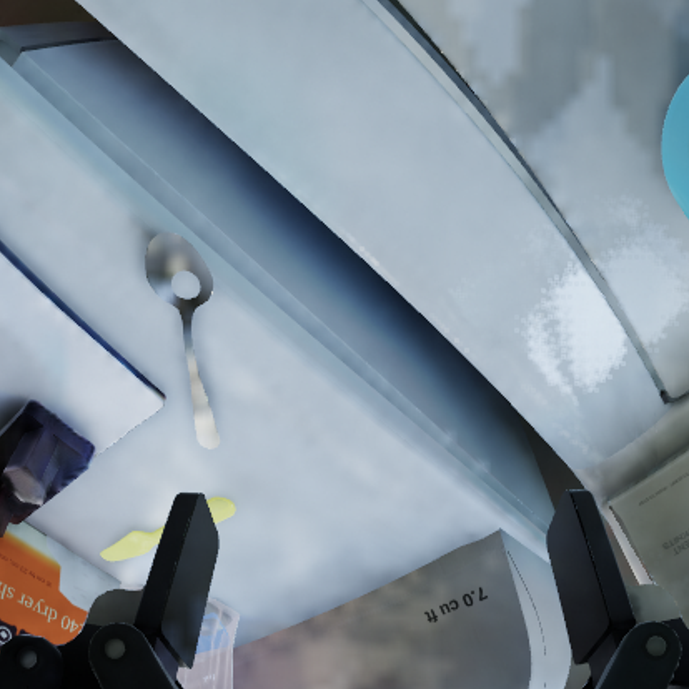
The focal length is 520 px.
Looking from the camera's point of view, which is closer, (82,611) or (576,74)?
(576,74)

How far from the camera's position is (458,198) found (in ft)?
0.788

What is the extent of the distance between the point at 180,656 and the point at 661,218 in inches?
11.27

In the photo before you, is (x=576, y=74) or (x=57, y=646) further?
(x=576, y=74)

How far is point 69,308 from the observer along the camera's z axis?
27.0 cm

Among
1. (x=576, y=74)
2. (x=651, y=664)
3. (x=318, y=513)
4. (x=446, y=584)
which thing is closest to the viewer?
(x=651, y=664)

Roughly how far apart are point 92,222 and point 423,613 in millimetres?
390

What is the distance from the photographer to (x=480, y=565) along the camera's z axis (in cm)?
38.4

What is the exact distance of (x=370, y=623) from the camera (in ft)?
1.408

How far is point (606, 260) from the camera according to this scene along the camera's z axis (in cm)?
25.7

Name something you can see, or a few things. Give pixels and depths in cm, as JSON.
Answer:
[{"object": "metal spoon", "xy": [163, 262], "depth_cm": 24.7}]

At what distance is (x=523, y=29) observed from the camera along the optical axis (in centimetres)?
19.0

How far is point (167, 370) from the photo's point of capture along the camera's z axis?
296mm

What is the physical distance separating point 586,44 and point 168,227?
0.224 m

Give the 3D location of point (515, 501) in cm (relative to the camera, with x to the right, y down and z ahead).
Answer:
(15.1, 13.9, 42.6)

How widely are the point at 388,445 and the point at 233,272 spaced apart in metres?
0.146

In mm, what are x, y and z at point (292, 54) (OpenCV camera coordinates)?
(-24, -127, 201)

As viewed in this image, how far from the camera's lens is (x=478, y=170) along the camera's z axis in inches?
9.13
